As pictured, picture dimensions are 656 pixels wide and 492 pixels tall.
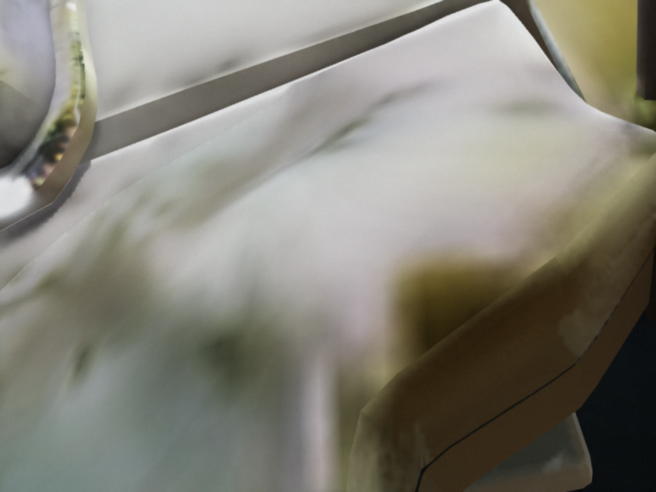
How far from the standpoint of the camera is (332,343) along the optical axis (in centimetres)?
8.6

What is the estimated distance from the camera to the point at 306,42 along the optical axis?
18.1 centimetres

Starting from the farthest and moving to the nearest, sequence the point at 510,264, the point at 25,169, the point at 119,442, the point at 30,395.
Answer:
the point at 25,169 > the point at 30,395 > the point at 119,442 > the point at 510,264

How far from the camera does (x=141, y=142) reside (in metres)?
0.187

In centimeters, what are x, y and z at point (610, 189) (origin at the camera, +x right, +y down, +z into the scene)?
(3.7, -0.7, 8.5)

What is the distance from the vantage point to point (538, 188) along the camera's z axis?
0.087 meters

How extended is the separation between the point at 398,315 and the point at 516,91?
2.33 inches

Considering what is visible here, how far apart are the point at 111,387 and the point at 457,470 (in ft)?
0.200

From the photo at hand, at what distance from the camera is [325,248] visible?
0.091 m

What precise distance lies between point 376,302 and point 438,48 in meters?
0.081

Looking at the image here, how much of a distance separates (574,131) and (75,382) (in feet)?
0.319

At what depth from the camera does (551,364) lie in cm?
9.8

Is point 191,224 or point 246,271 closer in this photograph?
point 246,271

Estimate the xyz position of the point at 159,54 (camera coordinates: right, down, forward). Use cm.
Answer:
(-5.4, -6.1, 20.5)

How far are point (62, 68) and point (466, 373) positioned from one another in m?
0.165

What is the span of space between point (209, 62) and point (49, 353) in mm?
100

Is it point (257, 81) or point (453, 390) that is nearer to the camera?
point (453, 390)

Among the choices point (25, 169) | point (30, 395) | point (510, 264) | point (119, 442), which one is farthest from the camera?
point (25, 169)

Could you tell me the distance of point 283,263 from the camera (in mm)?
94

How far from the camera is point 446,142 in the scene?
103mm

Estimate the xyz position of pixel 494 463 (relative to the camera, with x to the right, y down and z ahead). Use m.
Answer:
(0.031, 0.040, 0.118)

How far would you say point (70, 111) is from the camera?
0.601 feet

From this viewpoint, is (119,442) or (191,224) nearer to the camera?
(119,442)
